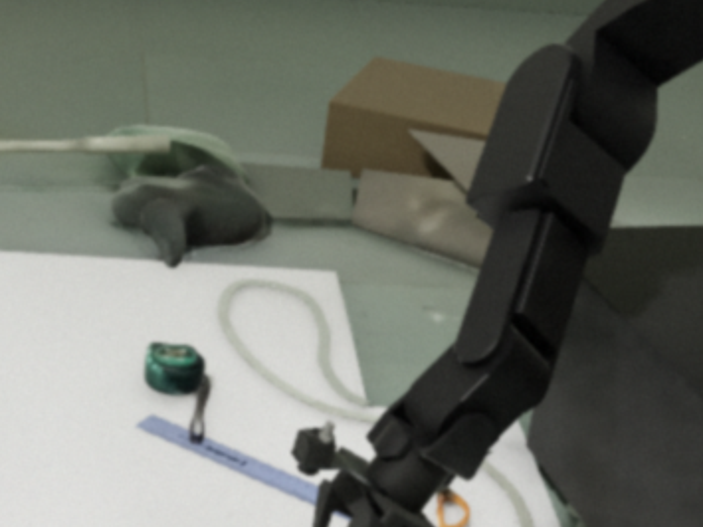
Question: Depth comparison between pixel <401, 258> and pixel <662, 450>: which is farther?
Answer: Pixel <401, 258>

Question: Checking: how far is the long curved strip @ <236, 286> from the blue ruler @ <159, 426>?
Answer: 0.33 meters

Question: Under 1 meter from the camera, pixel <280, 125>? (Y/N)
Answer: N

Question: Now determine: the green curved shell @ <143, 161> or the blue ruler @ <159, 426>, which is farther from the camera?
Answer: The green curved shell

